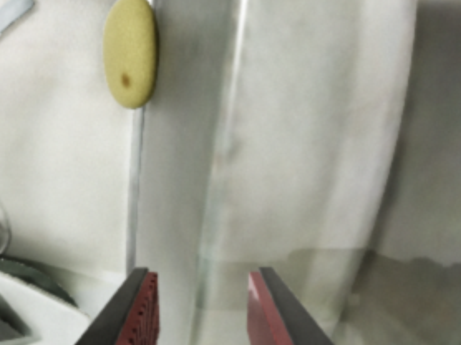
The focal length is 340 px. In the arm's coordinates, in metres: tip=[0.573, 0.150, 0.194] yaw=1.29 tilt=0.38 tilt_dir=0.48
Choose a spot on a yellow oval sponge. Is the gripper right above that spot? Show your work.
Yellow oval sponge: at (126, 35)
Going straight down, the gripper lands at: (135, 133)
Gap right in the picture: about -0.008 m
Gap up in the picture: about 0.089 m
Picture right, in the arm's axes = (cos(yaw), sin(yaw)) = (cos(1.29), sin(1.29)) = (0.277, 0.961)
Picture up, in the arm's axes = (-sin(yaw), cos(yaw)) = (-0.961, 0.277)
Move = gap right * picture right + gap up * picture up = -0.008 * (0.277, 0.961) + 0.089 * (-0.961, 0.277) = (-0.088, 0.017) m
Target = tip + move = (0.573, 0.150) + (-0.088, 0.017) = (0.485, 0.167) m
Length of the move = sqrt((-0.088)^2 + 0.017^2) = 0.090 m
Lined up (within 0.02 m)? 0.090 >= 0.02, so no
